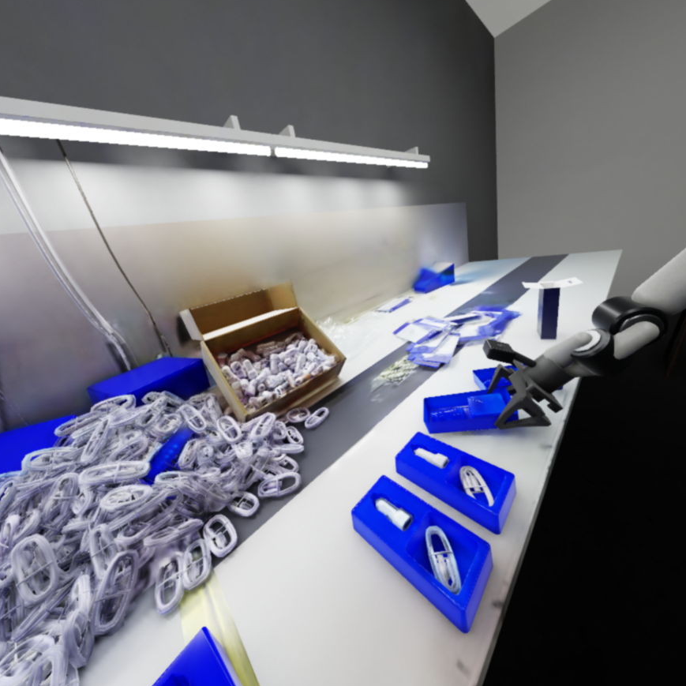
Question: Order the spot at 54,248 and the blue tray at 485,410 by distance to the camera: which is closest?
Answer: blue tray at 485,410

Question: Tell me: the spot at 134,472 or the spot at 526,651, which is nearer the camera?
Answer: spot at 134,472

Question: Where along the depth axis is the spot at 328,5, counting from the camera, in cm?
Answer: 101.3

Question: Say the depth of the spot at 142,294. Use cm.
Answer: 75.9

